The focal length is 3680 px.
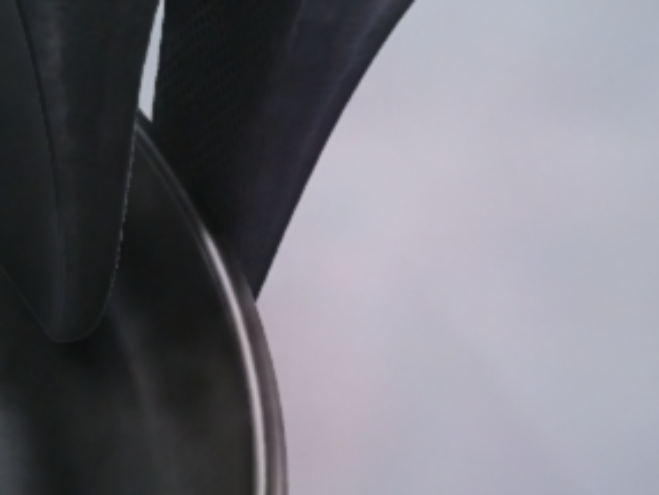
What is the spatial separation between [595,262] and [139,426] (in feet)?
0.35

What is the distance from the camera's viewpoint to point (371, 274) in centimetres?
51.4

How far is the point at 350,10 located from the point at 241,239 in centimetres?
3.5

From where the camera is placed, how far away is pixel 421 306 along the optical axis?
51.0 cm

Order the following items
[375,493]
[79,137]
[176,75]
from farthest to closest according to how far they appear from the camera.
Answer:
1. [375,493]
2. [176,75]
3. [79,137]

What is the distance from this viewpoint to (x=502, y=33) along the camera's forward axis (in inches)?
21.90

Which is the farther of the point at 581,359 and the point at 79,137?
the point at 581,359

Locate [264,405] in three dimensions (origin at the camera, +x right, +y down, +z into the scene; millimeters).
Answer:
(-7, 18, 416)

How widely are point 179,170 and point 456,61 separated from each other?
0.11 meters

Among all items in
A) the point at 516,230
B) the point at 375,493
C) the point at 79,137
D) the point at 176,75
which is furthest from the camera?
the point at 516,230

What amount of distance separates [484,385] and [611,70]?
72 millimetres

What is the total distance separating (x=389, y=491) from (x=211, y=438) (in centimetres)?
6.6

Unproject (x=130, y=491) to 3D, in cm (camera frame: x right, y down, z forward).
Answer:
(-2.3, 2.8, 42.4)

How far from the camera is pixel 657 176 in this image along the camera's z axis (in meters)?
0.53

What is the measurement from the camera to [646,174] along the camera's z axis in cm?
53.2

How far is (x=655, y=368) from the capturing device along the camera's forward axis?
50.2cm

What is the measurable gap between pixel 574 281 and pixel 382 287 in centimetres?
2.7

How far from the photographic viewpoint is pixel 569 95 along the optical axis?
54.5 cm

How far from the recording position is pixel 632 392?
1.634 feet

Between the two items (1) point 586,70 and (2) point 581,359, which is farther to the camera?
(1) point 586,70

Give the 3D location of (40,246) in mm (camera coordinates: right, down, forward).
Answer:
(-34, 0, 437)

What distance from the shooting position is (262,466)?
40.8 centimetres
